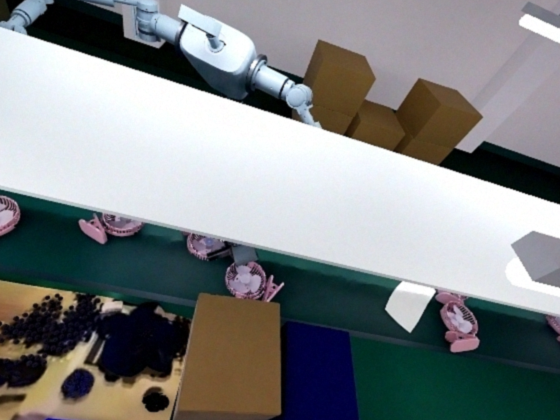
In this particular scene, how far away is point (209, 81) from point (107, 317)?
1.069 m

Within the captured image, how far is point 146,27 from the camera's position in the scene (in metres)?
1.249

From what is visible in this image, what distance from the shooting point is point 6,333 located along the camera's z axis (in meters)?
0.819

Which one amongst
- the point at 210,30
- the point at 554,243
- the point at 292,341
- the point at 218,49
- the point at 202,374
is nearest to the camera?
the point at 554,243

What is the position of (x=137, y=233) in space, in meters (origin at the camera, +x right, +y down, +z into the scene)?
(-0.584, 0.096, 1.163)

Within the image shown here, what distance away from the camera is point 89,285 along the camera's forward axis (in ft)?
3.219

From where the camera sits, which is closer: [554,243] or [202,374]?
[554,243]

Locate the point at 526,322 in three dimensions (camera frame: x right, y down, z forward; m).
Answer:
(1.290, 0.591, 1.543)

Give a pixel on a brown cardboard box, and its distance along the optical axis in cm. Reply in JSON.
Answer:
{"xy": [240, 391], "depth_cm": 71.0}

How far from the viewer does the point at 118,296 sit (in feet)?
3.243

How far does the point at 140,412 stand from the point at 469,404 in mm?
1199

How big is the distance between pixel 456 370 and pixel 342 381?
691 mm

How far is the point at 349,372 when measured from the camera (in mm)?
873

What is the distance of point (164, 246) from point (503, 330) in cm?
166.6

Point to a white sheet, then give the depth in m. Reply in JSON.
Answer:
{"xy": [404, 304], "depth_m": 1.359}

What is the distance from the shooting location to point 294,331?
900 millimetres

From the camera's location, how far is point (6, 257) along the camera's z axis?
0.954m

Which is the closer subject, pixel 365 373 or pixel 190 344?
pixel 190 344

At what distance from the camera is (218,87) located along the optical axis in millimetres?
1367
